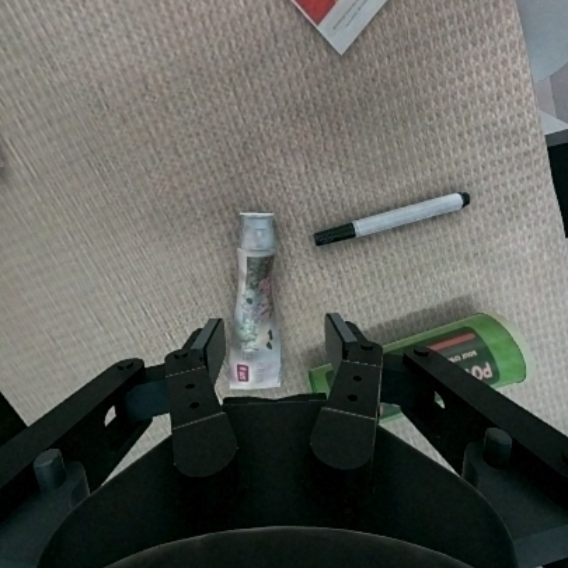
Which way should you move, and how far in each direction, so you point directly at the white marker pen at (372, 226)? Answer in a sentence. The horizontal and vertical correction to target the white marker pen at (372, 226) is 90mm to the right and 50mm up.
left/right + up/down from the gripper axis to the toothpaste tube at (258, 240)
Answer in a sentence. Centering the claw on the toothpaste tube means moving it 13mm to the left and 40mm up.
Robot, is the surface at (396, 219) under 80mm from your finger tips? No.
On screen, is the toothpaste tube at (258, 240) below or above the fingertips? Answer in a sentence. In the 2D image, the toothpaste tube at (258, 240) is above the fingertips.
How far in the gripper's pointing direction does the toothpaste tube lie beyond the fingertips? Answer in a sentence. Counting only the direction the gripper points, the toothpaste tube is ahead of the jaw tips by 101mm.
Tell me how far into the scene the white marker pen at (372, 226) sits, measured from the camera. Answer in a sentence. Measured from the camera, the white marker pen at (372, 226) is 261mm away.
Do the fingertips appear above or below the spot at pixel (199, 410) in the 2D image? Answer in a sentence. The fingertips appear above the spot at pixel (199, 410) in the 2D image.
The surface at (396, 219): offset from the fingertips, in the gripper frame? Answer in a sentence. Measured from the fingertips in the gripper's own frame, the surface at (396, 219) lies 112mm to the right, 57mm up and 121mm forward.
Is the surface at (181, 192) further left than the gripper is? Yes.
